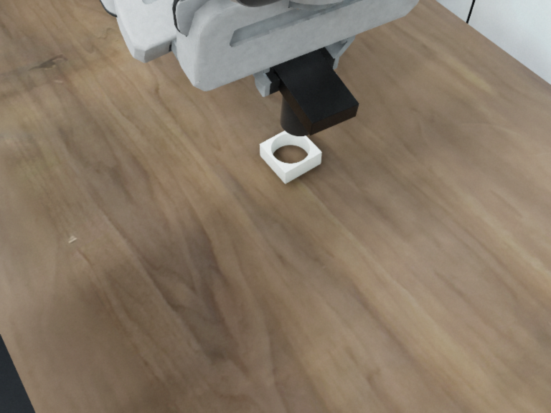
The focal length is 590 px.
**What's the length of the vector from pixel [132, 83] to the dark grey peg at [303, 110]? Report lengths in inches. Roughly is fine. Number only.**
12

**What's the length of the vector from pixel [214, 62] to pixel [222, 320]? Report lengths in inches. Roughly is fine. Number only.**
9

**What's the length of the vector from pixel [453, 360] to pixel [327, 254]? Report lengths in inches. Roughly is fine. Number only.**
6

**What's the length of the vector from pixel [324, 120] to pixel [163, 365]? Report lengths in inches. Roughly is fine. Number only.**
10

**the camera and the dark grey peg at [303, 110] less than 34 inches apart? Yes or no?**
Yes.

